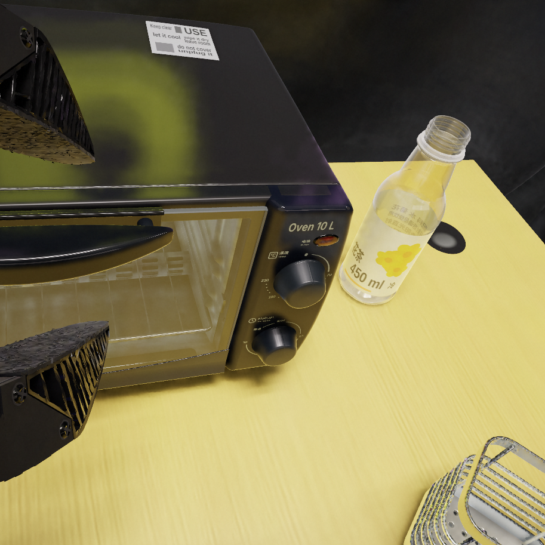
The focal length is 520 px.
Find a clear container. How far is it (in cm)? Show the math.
Position in the image: (393, 244)
Edge pixels: (360, 301), (453, 117)
Size in the image = √((453 − 360)² + (301 − 117)²) = 206 px
Real size ≈ 19.2 cm
Depth = focal length × real size / size in the image = 520 × 19.2 / 206 = 48.5 cm
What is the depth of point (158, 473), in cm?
39.6
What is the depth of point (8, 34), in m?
0.130
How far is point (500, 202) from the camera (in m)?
0.730
